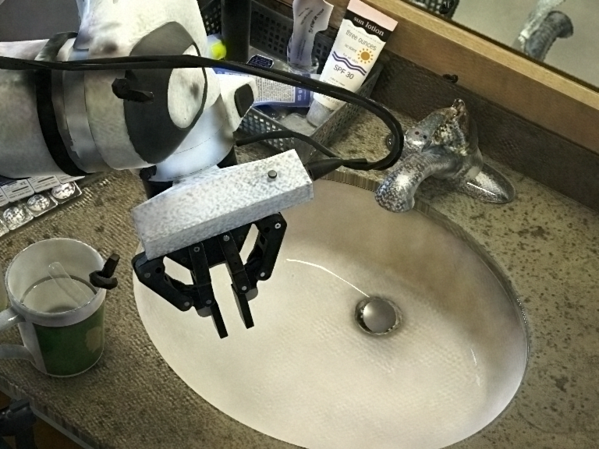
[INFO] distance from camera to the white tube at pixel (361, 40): 1.4 metres
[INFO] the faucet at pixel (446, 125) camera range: 1.4 metres
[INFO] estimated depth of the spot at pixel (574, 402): 1.2 metres
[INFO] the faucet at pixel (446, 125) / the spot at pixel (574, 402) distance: 0.3 metres
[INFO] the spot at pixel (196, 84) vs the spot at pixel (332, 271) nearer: the spot at pixel (196, 84)
